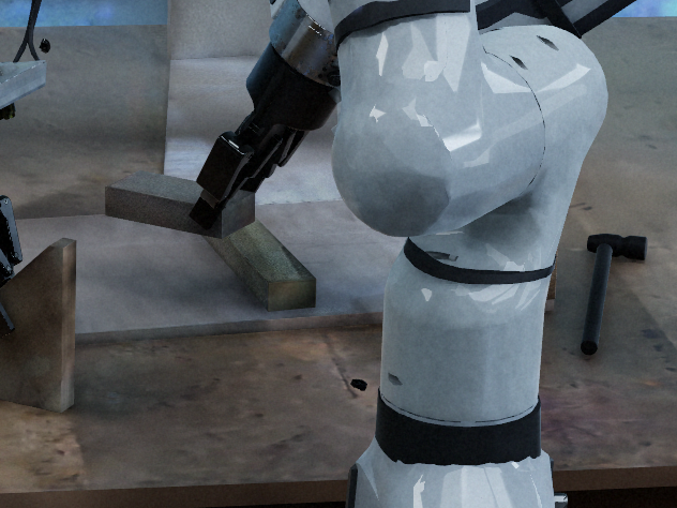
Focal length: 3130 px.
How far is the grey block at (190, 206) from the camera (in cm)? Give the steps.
Actual size ~ 13.0 cm
Opposite edges: (104, 189), (254, 219)
Apparent size = sqrt((254 - 104)**2 + (219 - 189)**2) = 153 px
Depth = focal length * actual size / apparent size = 3130 * 13.0 / 153 = 265.9 cm
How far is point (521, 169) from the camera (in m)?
2.064
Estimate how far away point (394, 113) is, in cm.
200.5
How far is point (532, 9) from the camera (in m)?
2.389
